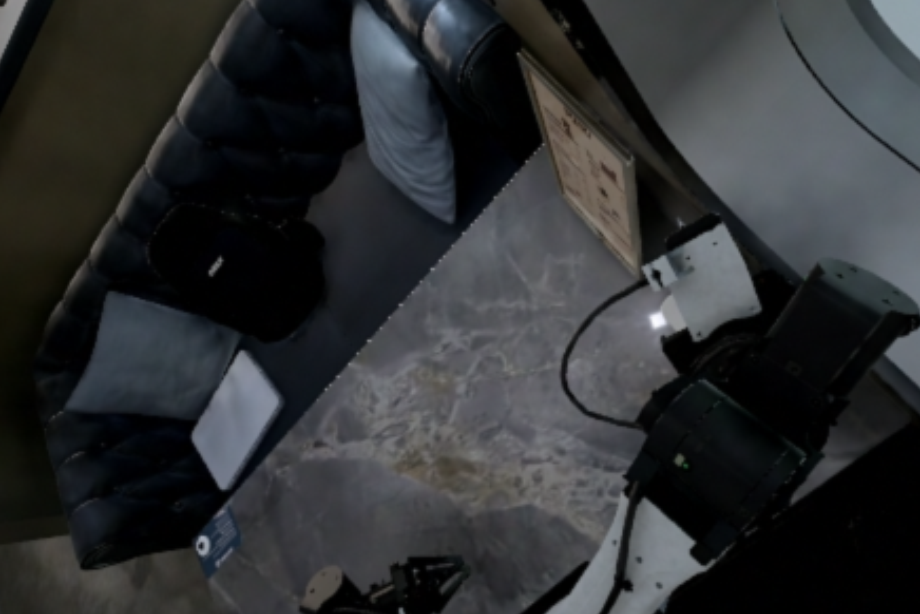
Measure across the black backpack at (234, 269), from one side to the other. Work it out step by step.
Real size ~ 33.8 cm
Edge pixels: (213, 320), (257, 217)
Apparent size = sqrt((257 - 213)**2 + (320 - 217)**2) = 112 px
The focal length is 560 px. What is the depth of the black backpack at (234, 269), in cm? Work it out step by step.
Distance from the camera = focal length * real size / apparent size = 560 * 33.8 / 112 = 169.0 cm
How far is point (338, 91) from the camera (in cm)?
150.0
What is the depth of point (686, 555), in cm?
30.7
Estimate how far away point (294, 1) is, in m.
1.312
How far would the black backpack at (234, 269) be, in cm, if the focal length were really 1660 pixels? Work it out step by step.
Distance from the camera = focal length * real size / apparent size = 1660 * 33.8 / 112 = 501.0 cm
